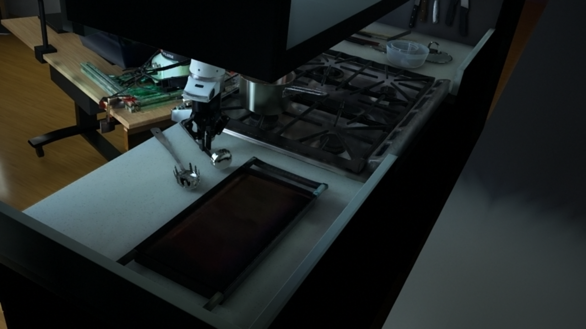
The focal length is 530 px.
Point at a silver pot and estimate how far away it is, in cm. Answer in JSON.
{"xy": [258, 96], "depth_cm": 153.1}
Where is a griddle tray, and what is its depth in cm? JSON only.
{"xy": [224, 222], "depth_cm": 116.1}
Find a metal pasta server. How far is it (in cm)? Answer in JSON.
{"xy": [192, 176], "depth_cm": 132.7}
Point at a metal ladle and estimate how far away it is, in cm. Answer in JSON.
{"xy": [223, 160], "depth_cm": 134.3}
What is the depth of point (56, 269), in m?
0.970
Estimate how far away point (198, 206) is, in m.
1.203
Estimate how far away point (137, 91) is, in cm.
203.7
